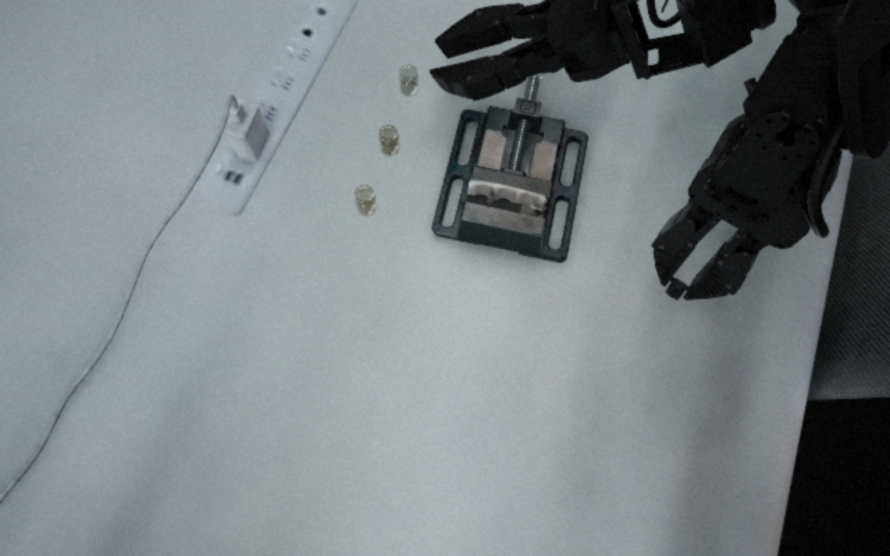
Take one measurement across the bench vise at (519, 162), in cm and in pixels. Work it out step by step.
Actual span ≈ 13.7 cm
Edge pixels: (452, 147), (582, 176)
Span in pixels = √((582 − 452)² + (176 − 147)²) = 133 px
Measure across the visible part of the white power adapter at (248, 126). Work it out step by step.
Actual span ≈ 5.6 cm
Edge pixels: (237, 154), (258, 104)
Span in pixels = √((258 − 237)² + (154 − 104)²) = 54 px
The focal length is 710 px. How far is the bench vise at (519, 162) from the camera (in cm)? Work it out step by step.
Distance = focal length × actual span ÷ span in pixels = 710 × 13.7 ÷ 133 = 73.1 cm
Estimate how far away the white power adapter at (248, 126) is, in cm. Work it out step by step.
Distance = focal length × actual span ÷ span in pixels = 710 × 5.6 ÷ 54 = 73.6 cm
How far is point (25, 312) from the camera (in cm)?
67.4
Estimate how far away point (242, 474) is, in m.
0.620
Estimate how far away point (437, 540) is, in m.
0.602
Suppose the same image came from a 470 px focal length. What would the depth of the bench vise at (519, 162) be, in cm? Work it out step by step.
Distance = focal length × actual span ÷ span in pixels = 470 × 13.7 ÷ 133 = 48.4 cm
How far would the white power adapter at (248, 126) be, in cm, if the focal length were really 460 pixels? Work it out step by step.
Distance = focal length × actual span ÷ span in pixels = 460 × 5.6 ÷ 54 = 47.7 cm
